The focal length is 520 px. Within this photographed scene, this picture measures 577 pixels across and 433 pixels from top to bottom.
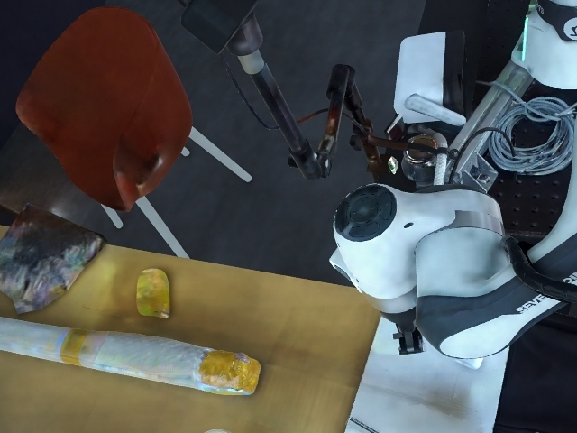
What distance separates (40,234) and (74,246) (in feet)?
0.44

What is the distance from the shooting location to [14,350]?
1.06 m

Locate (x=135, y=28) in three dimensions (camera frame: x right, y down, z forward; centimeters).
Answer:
(-50.7, -62.4, 173.6)

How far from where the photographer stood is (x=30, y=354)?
1.05 m

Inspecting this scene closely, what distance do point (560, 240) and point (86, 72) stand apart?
1916 mm

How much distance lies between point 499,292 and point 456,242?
3.14 inches

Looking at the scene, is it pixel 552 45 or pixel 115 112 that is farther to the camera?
pixel 115 112

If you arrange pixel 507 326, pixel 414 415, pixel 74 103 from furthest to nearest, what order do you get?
pixel 74 103 → pixel 414 415 → pixel 507 326

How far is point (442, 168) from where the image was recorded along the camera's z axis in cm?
80.4

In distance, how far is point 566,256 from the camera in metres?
0.40

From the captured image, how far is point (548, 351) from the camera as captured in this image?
2.438ft

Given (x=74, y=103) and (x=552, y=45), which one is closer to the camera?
(x=552, y=45)

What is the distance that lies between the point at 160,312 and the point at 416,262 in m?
0.62

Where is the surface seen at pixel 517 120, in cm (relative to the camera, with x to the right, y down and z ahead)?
(37.6, -15.8, 85.6)

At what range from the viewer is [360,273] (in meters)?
0.58

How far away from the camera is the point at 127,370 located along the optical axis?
3.077 ft

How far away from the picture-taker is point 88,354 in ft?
3.21
